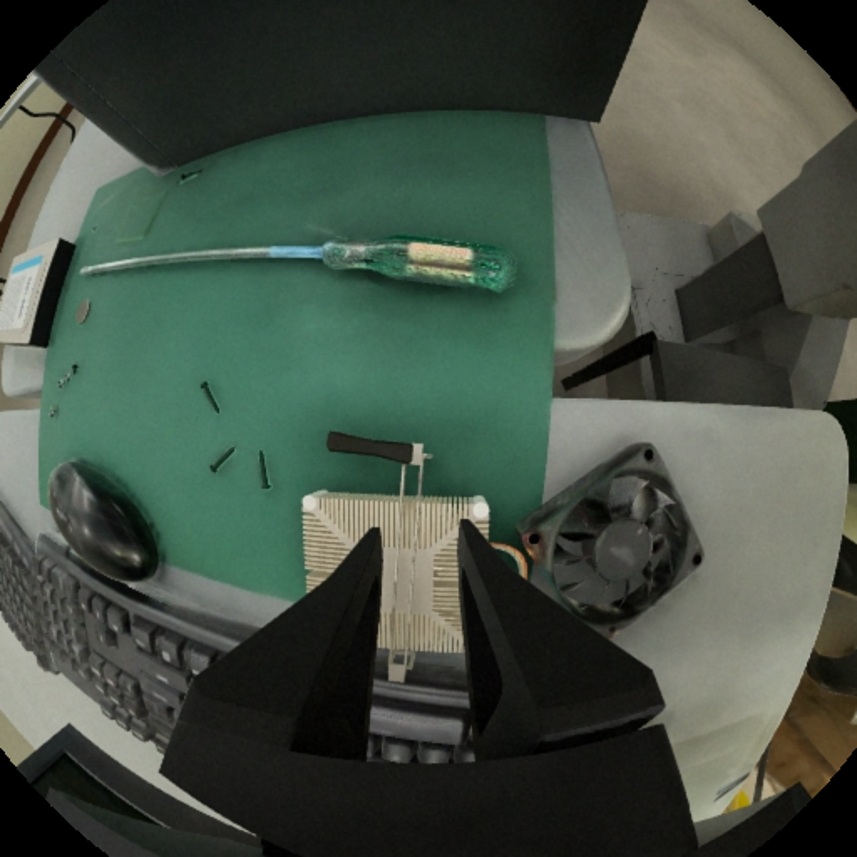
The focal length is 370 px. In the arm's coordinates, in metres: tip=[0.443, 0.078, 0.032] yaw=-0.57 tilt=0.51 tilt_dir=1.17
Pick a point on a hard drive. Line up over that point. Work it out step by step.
Hard drive: pixel (34, 310)
Spot straight below the gripper: (427, 517)
Offset right in the image ≈ -0.346 m
Offset up in the image ≈ 0.139 m
Image right, in the arm's axes = (cos(yaw), sin(yaw)) = (cos(-0.57), sin(-0.57)) = (0.842, -0.540)
Image up, in the arm's axes = (-sin(yaw), cos(yaw)) = (0.540, 0.842)
Move = offset right · image right + offset up · image up = -0.346 · (0.842, -0.540) + 0.139 · (0.540, 0.842) = (-0.216, 0.304) m
New position = tip + move = (0.443, 0.078) + (-0.216, 0.304) = (0.227, 0.382) m
Length of the move = √((-0.216)² + 0.304²) = 0.373 m
Lined up before moving (within 0.02 m)? 0.373 ≥ 0.02, so no
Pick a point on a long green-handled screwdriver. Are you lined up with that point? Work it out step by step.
Long green-handled screwdriver: pixel (399, 251)
Spot straight below the gripper: (427, 517)
Offset right in the image ≈ -0.013 m
Offset up in the image ≈ 0.113 m
Image right, in the arm's axes = (cos(yaw), sin(yaw)) = (cos(-0.57), sin(-0.57)) = (0.842, -0.540)
Image up, in the arm's axes = (-sin(yaw), cos(yaw)) = (0.540, 0.842)
Move = offset right · image right + offset up · image up = -0.013 · (0.842, -0.540) + 0.113 · (0.540, 0.842) = (0.050, 0.102) m
New position = tip + move = (0.443, 0.078) + (0.050, 0.102) = (0.493, 0.180) m
Length of the move = √(0.050² + 0.102²) = 0.114 m
Lined up (within 0.02 m)? 0.114 ≥ 0.02, so no
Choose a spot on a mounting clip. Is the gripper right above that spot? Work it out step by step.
Mounting clip: pixel (397, 452)
Spot straight below the gripper: (427, 517)
Offset right in the image ≈ -0.011 m
Offset up in the image ≈ 0.026 m
Image right, in the arm's axes = (cos(yaw), sin(yaw)) = (cos(-0.57), sin(-0.57)) = (0.842, -0.540)
Image up, in the arm's axes = (-sin(yaw), cos(yaw)) = (0.540, 0.842)
Move = offset right · image right + offset up · image up = -0.011 · (0.842, -0.540) + 0.026 · (0.540, 0.842) = (0.005, 0.028) m
New position = tip + move = (0.443, 0.078) + (0.005, 0.028) = (0.448, 0.106) m
Length of the move = √(0.005² + 0.028²) = 0.028 m
Lined up (within 0.02 m)? 0.028 ≥ 0.02, so no
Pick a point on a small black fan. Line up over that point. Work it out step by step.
Small black fan: pixel (611, 521)
Spot straight below the gripper: (427, 517)
Offset right in the image ≈ 0.081 m
Offset up in the image ≈ -0.005 m
Image right, in the arm's axes = (cos(yaw), sin(yaw)) = (cos(-0.57), sin(-0.57)) = (0.842, -0.540)
Image up, in the arm's axes = (-sin(yaw), cos(yaw)) = (0.540, 0.842)
Move = offset right · image right + offset up · image up = 0.081 · (0.842, -0.540) + (-0.005) · (0.540, 0.842) = (0.066, -0.048) m
New position = tip + move = (0.443, 0.078) + (0.066, -0.048) = (0.509, 0.030) m
Length of the move = √(0.066² + (-0.048)²) = 0.082 m
Lined up before moving (within 0.02 m)? 0.082 ≥ 0.02, so no
